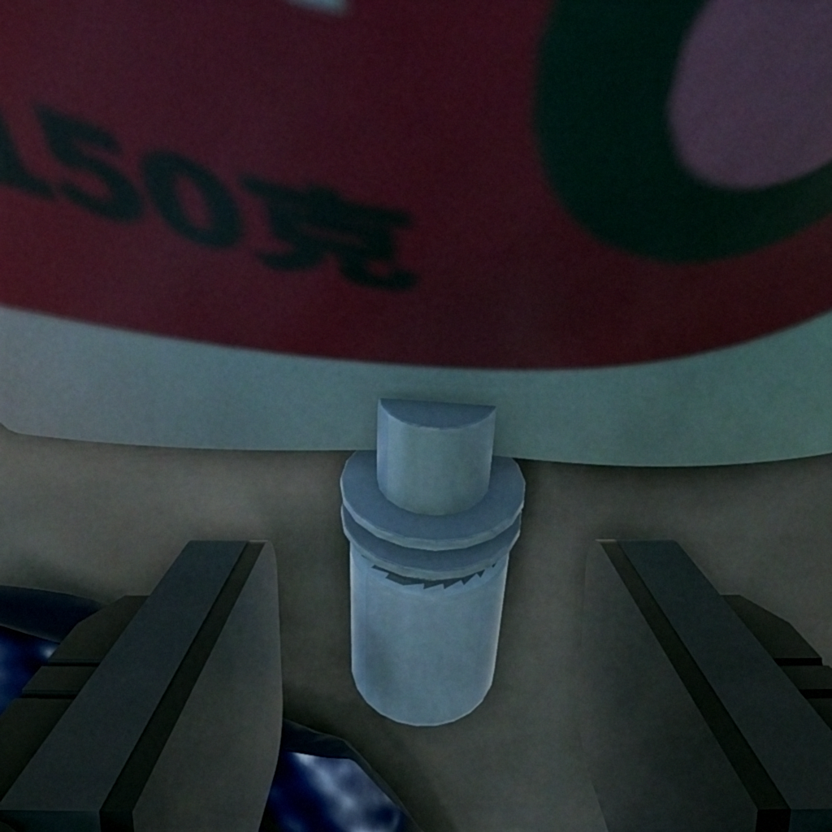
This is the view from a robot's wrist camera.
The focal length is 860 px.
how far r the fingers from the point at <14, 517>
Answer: 2.0 inches
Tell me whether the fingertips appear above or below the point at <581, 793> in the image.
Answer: above
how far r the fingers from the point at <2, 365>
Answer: 1.8 inches
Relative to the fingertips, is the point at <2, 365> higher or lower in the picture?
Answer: higher
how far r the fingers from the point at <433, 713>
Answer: 0.4 inches
